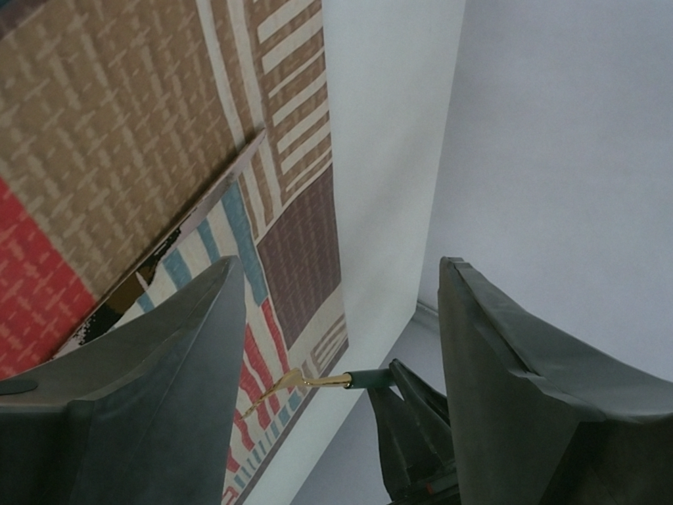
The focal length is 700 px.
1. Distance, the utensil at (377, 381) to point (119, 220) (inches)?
approximately 8.9 inches
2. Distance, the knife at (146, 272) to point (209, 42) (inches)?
approximately 4.5 inches
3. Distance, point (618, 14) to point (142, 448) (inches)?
approximately 24.2 inches
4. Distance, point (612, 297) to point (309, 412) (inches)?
approximately 15.8 inches
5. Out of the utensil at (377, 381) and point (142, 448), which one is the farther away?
the utensil at (377, 381)
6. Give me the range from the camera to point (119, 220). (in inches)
approximately 12.4 inches
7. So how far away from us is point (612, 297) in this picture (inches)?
approximately 34.1 inches
